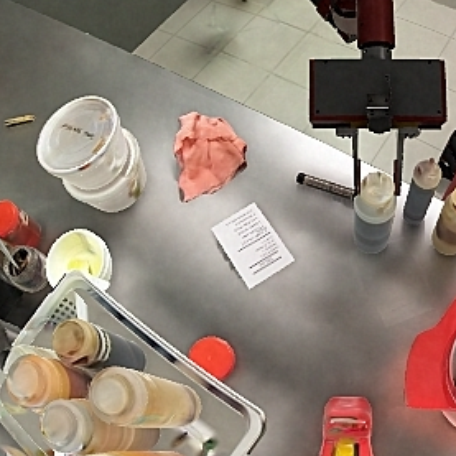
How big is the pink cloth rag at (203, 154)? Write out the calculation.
Physical size: about 11.9 cm
Endpoints: (176, 158), (246, 150)
Size in the image = sqrt((246 - 176)^2 + (158 - 150)^2) = 70 px
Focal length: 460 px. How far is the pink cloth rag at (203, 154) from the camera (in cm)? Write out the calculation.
Depth = focal length * physical size / size in the image = 460 * 11.9 / 70 = 78.2 cm
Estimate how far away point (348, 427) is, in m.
0.458
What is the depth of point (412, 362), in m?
0.483
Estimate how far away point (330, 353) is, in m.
0.589
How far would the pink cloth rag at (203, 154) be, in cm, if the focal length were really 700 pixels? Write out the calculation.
Depth = focal length * physical size / size in the image = 700 * 11.9 / 70 = 119.0 cm
